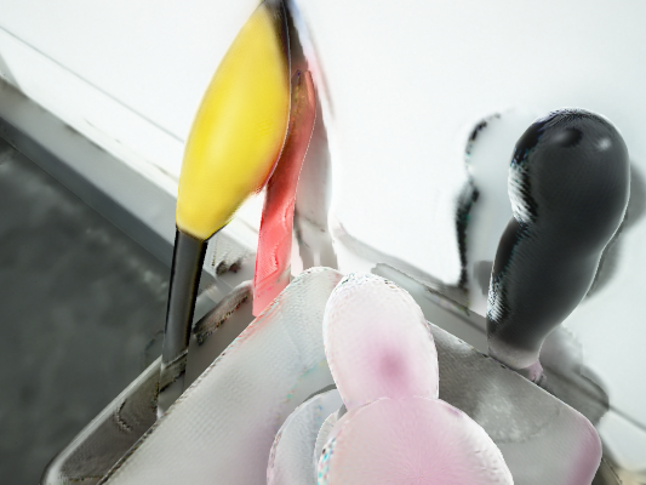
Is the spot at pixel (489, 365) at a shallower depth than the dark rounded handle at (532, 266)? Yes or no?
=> no
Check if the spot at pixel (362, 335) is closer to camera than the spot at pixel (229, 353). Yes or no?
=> yes
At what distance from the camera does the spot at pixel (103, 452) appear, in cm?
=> 16.1
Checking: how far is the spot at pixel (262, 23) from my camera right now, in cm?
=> 13.6
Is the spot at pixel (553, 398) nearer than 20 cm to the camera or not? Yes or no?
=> yes
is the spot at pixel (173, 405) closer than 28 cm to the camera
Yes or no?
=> yes
